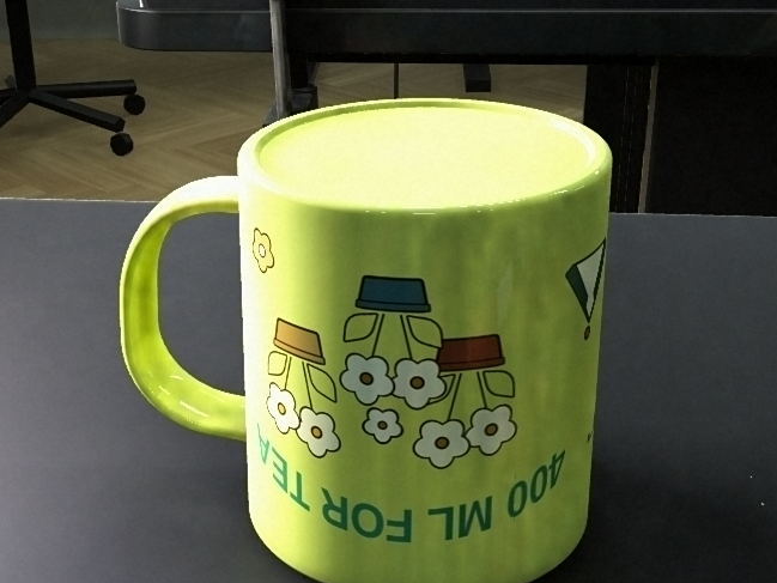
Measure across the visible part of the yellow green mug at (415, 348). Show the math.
Physical size ≈ 12.1 cm
Edges: (121, 328), (598, 362)
Size in the image = sqrt((598 - 121)^2 + (362 - 328)^2) = 478 px
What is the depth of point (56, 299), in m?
0.453
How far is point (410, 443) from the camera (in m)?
0.269
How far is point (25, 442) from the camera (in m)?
0.362
